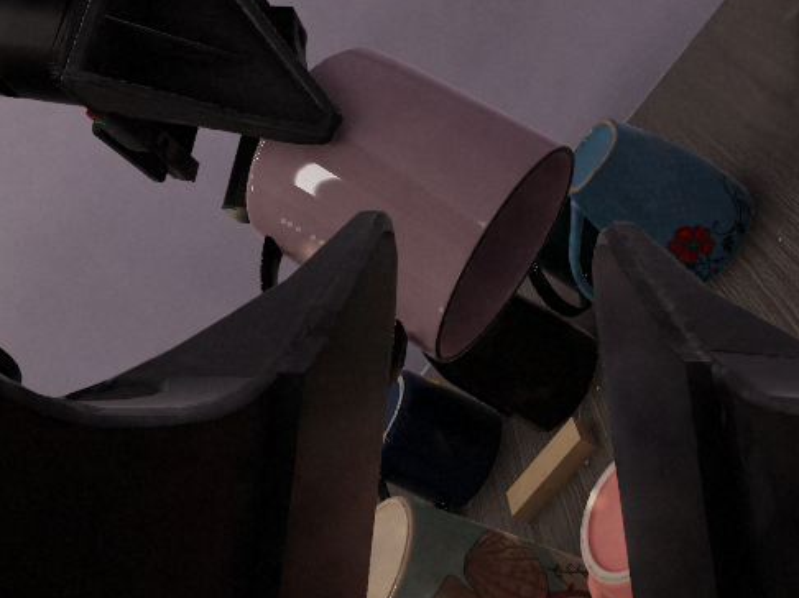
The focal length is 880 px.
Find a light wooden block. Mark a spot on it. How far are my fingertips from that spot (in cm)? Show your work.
Where the fingertips would meet: at (498, 210), depth ≈ 14.3 cm
Light wooden block: at (576, 442), depth ≈ 56.5 cm
Ahead = object depth - fingertip depth = 56.5 - 14.3 = 42.2 cm
Right of the fingertips ≈ 4.3 cm
Down from the fingertips ≈ 10.7 cm
Distance = sqrt(ahead^2 + right^2 + down^2) = sqrt(42.2^2 + 4.3^2 + 10.7^2) = 43.7 cm
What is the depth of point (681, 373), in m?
0.087
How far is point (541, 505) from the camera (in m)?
0.585
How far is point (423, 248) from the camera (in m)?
0.276
